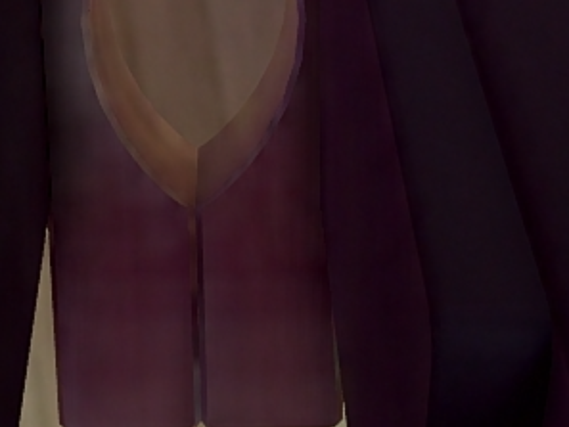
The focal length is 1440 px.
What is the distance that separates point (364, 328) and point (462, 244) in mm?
16

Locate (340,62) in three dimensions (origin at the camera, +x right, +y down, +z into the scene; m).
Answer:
(0.002, -0.007, 0.062)

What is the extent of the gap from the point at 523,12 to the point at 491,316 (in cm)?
1.5

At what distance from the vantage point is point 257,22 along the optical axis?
25.6 cm

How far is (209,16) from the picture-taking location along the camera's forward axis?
254 mm

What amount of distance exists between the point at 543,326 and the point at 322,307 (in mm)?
42

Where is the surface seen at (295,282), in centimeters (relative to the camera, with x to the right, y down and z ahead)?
(0.1, 0.4, 7.9)

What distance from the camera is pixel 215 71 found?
25.8 centimetres

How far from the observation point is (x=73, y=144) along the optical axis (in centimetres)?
7.6

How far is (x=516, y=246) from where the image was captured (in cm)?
3.9

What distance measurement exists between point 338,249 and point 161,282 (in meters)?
0.015

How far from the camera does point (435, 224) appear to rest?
1.58 inches

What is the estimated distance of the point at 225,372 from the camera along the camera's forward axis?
0.262ft

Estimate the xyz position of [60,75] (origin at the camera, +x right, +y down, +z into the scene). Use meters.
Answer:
(-0.012, -0.007, 0.075)

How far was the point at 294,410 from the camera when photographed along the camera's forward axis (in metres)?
0.081

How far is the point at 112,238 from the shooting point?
0.077 meters
